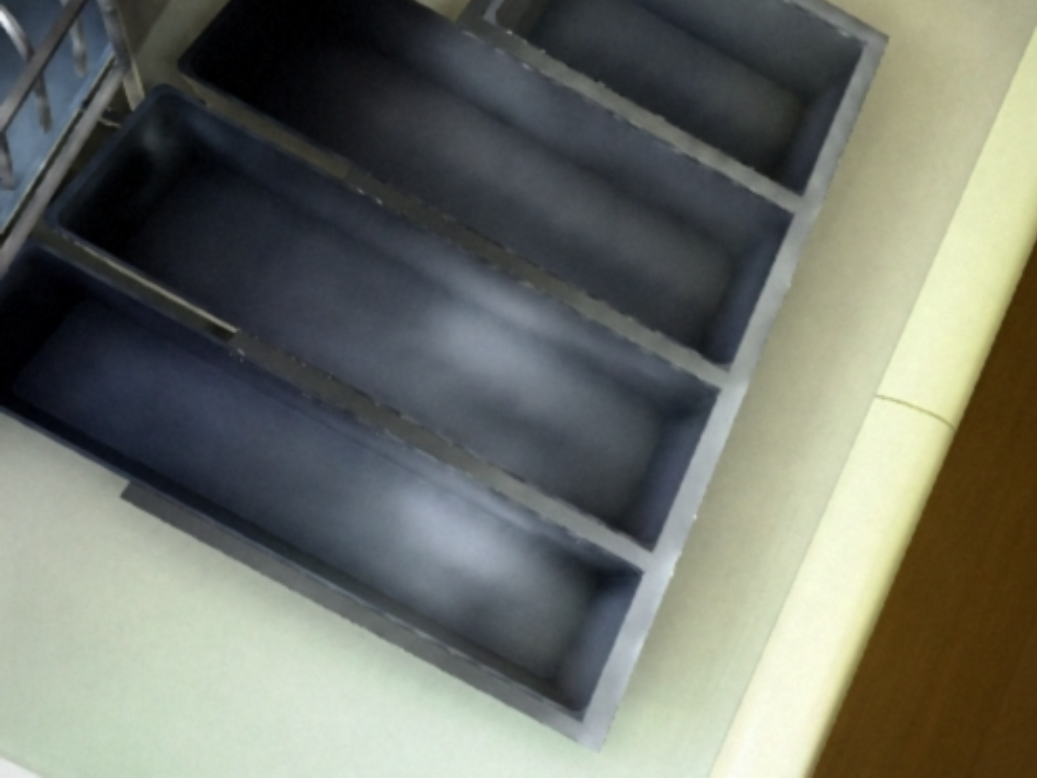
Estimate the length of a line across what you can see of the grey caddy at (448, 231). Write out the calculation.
Physical span: about 19.9 cm
Edges: (204, 101), (746, 390)
Span in pixels = sqrt((746 - 204)^2 + (390 - 101)^2) = 614 px
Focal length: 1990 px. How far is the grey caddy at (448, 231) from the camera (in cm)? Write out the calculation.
Depth = focal length * physical span / span in pixels = 1990 * 19.9 / 614 = 64.5 cm
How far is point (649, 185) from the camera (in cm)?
66.5
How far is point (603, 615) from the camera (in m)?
0.612
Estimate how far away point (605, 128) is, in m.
0.649
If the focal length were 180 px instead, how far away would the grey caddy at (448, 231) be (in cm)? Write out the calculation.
Depth = focal length * physical span / span in pixels = 180 * 19.9 / 614 = 5.8 cm
